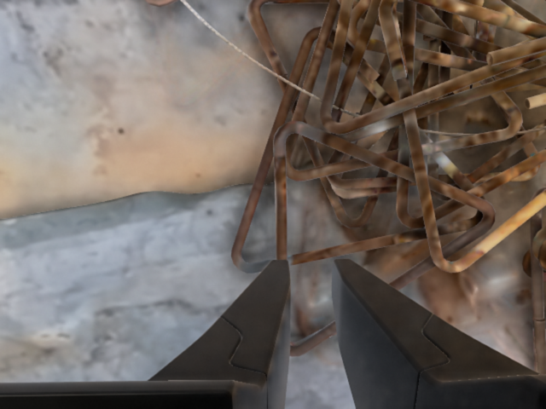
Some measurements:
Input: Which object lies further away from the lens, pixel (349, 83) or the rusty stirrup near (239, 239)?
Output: The rusty stirrup near (239, 239)
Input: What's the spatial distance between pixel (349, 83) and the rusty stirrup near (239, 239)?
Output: 9.2 cm
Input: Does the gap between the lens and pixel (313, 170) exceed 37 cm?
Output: No
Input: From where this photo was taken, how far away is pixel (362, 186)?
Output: 22.2 cm
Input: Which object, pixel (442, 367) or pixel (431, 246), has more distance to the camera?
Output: Pixel (431, 246)
